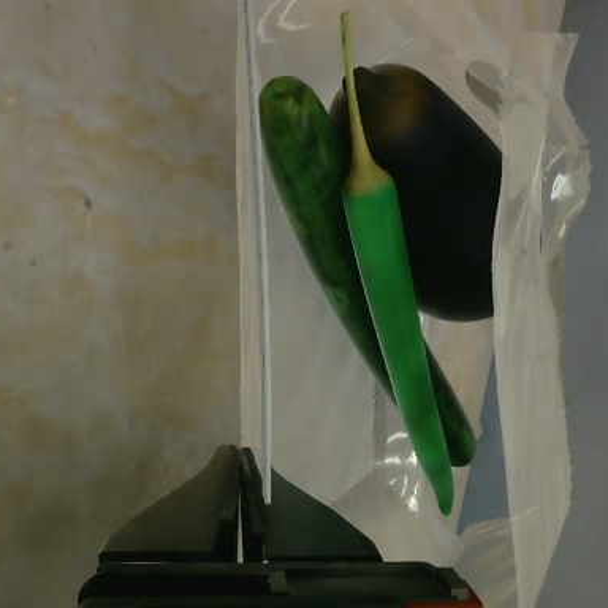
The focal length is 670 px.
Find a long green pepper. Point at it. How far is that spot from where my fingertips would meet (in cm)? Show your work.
Where the fingertips would meet: pixel (241, 492), depth ≈ 19.3 cm
Long green pepper: pixel (366, 212), depth ≈ 21.9 cm
Ahead = object depth − fingertip depth = 21.9 − 19.3 = 2.6 cm
Right of the fingertips ≈ 4.1 cm
Down from the fingertips ≈ -8.5 cm
Total distance = √(ahead² + right² + down²) = √(2.6² + 4.1² + (-8.5)²) = 9.8 cm
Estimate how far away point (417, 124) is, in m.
0.224
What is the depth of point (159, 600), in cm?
9.9
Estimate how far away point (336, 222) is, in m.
0.235
